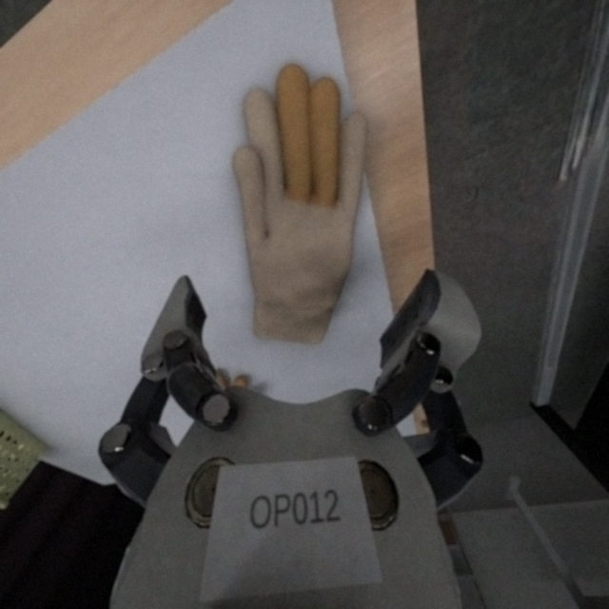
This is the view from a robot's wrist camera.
From the look of it, pixel <448, 466> is 6 centimetres from the camera.
From the viewpoint of this photo, pixel <405, 60> is 13 centimetres away.
The camera sees pixel <451, 246> at a depth of 81 centimetres.
